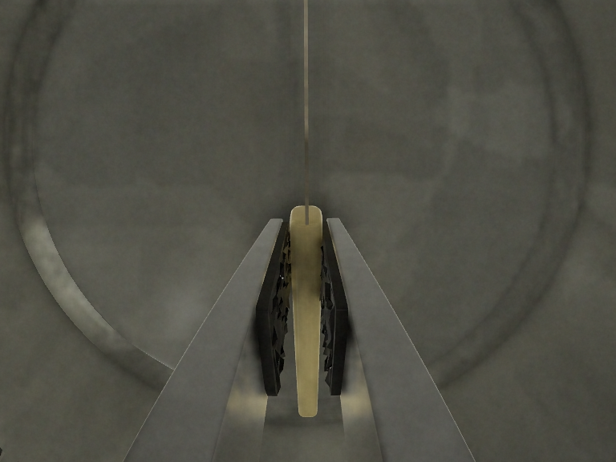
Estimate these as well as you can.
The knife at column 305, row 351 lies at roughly 9.3cm from the camera.
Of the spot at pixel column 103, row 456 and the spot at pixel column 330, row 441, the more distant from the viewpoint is the spot at pixel column 330, row 441.
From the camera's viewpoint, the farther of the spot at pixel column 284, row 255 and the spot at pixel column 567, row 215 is the spot at pixel column 567, row 215.
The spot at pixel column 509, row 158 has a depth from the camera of 9.3cm.
